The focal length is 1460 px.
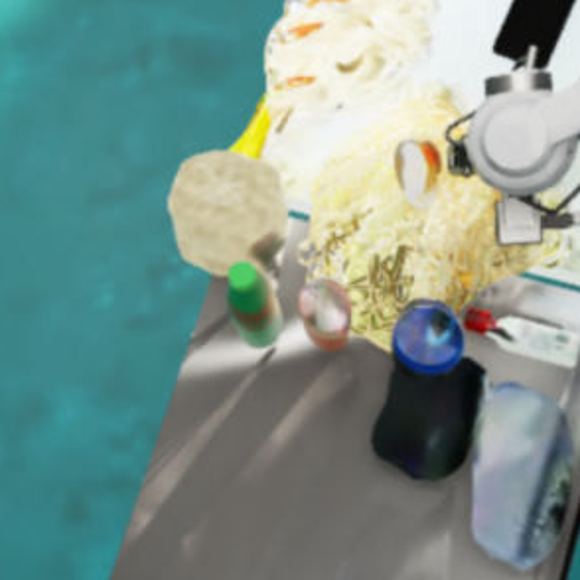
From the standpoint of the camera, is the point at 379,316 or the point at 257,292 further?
the point at 379,316

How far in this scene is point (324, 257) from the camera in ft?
5.716

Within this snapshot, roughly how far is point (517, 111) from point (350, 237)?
501mm

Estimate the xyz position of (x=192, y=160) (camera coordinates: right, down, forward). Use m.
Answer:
(-0.107, -0.142, 1.604)

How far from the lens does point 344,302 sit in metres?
1.607

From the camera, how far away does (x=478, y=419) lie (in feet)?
5.589

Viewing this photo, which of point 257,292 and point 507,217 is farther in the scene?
point 257,292

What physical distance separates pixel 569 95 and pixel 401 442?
566mm

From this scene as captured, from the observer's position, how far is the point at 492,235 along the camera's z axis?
173.8cm

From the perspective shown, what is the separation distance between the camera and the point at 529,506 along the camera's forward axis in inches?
64.57

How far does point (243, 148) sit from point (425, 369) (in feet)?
1.357

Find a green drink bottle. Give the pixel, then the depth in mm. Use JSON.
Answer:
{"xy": [261, 328], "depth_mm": 1656}

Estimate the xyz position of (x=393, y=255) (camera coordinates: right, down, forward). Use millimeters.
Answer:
(120, -40, 1709)

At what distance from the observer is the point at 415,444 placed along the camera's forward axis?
1.681 metres

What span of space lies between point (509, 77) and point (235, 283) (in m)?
0.422

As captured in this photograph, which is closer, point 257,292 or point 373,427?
point 257,292

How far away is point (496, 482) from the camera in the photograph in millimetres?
1649

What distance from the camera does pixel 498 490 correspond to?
5.398ft
